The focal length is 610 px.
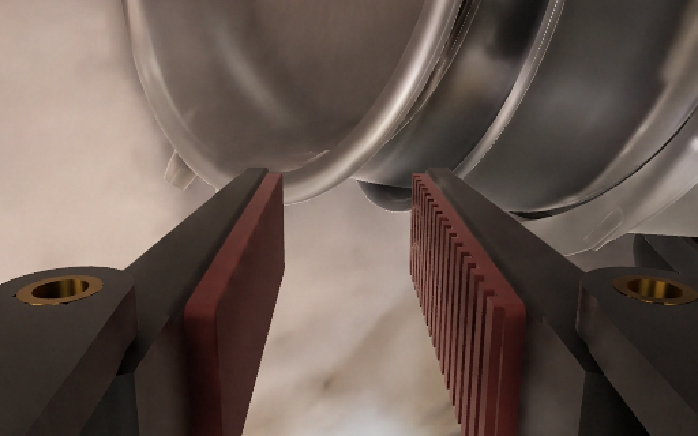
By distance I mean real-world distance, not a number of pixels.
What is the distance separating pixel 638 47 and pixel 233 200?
14.6cm

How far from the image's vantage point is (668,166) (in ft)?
0.64

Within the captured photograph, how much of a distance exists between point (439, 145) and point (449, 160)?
0.45 inches

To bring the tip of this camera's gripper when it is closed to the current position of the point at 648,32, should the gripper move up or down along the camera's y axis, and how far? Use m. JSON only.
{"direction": "up", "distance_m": 0.057}

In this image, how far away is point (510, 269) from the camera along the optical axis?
66mm

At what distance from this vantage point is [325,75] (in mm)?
290

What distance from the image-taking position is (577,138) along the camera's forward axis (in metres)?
0.21

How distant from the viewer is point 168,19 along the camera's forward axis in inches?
12.51

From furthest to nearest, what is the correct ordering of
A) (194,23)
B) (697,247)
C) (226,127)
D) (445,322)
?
(697,247) > (194,23) > (226,127) > (445,322)

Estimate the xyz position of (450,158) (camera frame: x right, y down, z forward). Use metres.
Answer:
(0.039, -0.023, 0.234)

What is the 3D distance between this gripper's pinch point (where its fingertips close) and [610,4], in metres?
0.11

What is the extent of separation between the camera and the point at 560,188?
0.773 feet

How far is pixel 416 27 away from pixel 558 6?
40 millimetres

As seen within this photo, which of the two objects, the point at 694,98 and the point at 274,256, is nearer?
the point at 274,256

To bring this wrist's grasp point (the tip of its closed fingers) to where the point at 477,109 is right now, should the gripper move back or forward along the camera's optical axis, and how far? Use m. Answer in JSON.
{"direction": "forward", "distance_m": 0.086}

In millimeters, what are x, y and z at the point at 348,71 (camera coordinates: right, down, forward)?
(0, -67, 278)

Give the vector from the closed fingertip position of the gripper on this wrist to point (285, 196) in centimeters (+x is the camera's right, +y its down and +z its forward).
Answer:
(-2.5, -1.0, 11.4)

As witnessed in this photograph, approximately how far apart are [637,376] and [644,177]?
0.610 ft

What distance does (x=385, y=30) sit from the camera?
25.8 centimetres

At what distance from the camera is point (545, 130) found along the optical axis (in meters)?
0.20

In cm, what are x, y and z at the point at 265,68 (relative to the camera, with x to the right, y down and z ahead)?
(-4.4, -7.8, 32.0)

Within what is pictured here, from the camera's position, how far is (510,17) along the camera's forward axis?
189mm

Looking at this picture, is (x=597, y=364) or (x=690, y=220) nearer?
(x=597, y=364)

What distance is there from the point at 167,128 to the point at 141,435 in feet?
0.90

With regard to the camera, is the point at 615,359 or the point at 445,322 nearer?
the point at 615,359

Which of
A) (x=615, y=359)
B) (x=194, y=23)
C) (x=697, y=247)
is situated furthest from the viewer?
(x=697, y=247)
